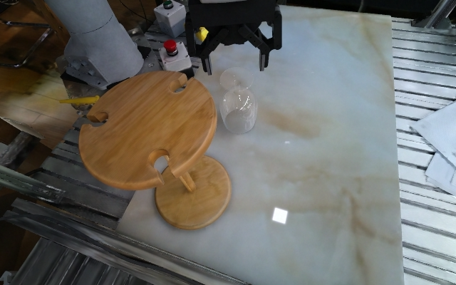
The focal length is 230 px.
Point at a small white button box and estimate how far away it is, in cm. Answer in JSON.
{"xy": [169, 21], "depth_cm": 68.2}
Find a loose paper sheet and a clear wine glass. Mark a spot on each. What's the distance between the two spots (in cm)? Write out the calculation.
Loose paper sheet: at (447, 169), depth ~ 44.8 cm
Clear wine glass: at (233, 104), depth ~ 46.0 cm
Difference across the image ~ 43.8 cm
Depth difference = 46.0 - 44.8 = 1.2 cm
Total distance = sqrt(difference across the image**2 + depth difference**2) = sqrt(43.8**2 + 1.2**2) = 43.8 cm
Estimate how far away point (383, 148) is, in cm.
48.3
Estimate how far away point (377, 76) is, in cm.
58.1
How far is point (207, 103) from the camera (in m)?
0.258
